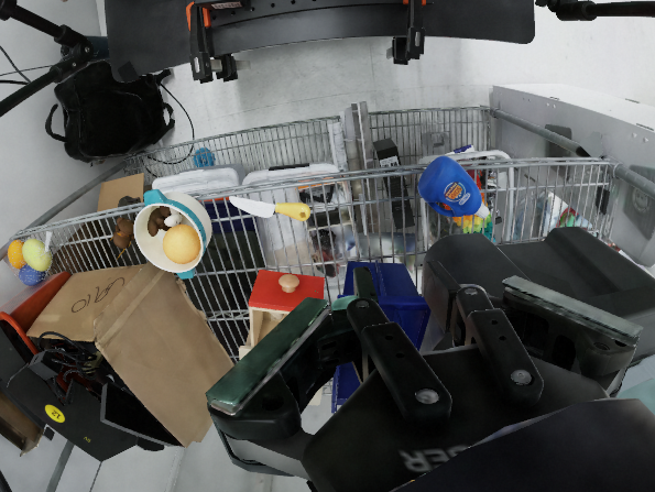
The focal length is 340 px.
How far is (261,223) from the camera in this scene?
1015mm

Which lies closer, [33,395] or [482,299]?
[482,299]

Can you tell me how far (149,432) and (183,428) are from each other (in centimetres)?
9.6

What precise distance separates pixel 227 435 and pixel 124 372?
512 millimetres

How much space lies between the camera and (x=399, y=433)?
0.223ft

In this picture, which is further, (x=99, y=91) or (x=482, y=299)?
(x=99, y=91)

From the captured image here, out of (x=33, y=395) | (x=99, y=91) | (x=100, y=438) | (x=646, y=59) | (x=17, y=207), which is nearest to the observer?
(x=33, y=395)

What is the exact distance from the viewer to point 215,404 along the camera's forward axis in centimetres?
7.7

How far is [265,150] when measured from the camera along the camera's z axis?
1207mm

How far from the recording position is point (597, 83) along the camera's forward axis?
960mm

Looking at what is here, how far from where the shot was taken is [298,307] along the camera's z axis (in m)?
0.12

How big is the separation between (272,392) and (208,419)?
2.263ft

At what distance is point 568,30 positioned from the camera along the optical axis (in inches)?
34.32

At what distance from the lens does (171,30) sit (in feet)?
1.16

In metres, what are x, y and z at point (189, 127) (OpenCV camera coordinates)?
(-0.533, -0.449, 1.163)

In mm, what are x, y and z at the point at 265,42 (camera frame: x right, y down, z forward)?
(-82, -255, 366)

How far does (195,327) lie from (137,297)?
0.16 m
